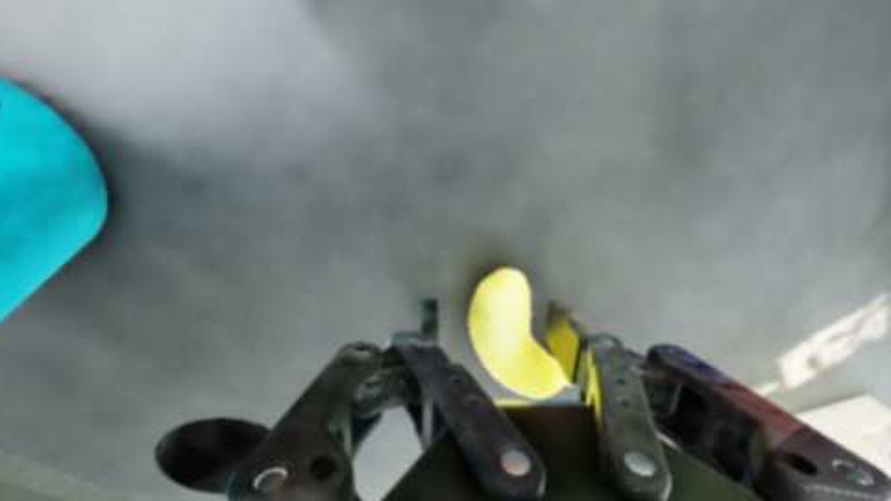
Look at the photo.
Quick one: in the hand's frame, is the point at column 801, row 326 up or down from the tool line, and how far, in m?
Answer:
down 0.035 m
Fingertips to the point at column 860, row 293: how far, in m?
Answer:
0.253 m
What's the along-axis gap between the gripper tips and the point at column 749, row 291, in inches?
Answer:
1.2 in
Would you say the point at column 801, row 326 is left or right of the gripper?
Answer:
right
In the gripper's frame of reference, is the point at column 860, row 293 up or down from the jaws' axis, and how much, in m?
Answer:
down 0.011 m
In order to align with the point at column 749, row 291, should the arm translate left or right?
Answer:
right
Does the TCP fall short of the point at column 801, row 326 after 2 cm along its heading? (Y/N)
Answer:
Y
